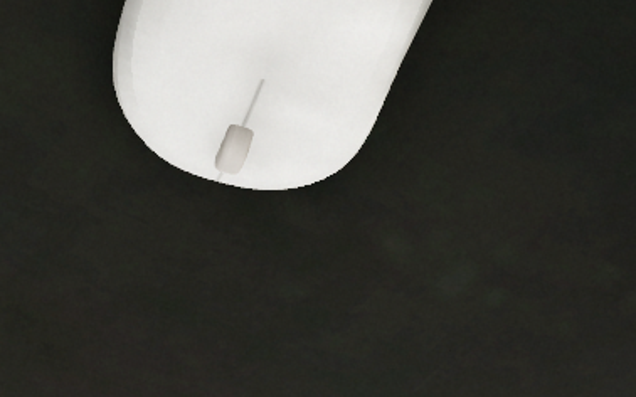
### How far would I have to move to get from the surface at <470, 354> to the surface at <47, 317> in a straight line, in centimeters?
13.6 centimeters.

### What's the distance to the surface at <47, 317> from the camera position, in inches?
11.2 inches.

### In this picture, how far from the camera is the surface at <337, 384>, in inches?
12.0 inches.

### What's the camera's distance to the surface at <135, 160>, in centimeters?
24.1 centimeters.

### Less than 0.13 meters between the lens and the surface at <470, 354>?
No.

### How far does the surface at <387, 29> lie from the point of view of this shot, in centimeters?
17.9 centimeters.

